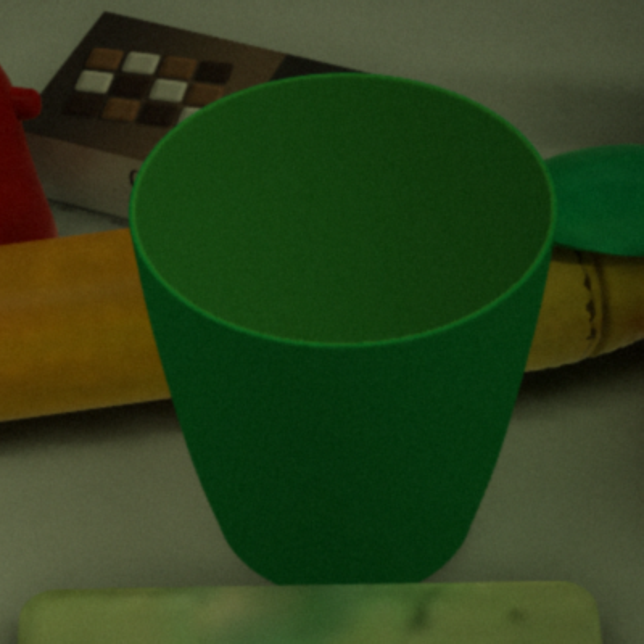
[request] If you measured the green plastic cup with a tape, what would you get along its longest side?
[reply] Approximately 97 millimetres.
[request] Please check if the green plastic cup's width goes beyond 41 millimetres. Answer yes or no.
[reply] Yes.
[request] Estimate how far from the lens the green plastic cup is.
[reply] Approximately 495 millimetres.
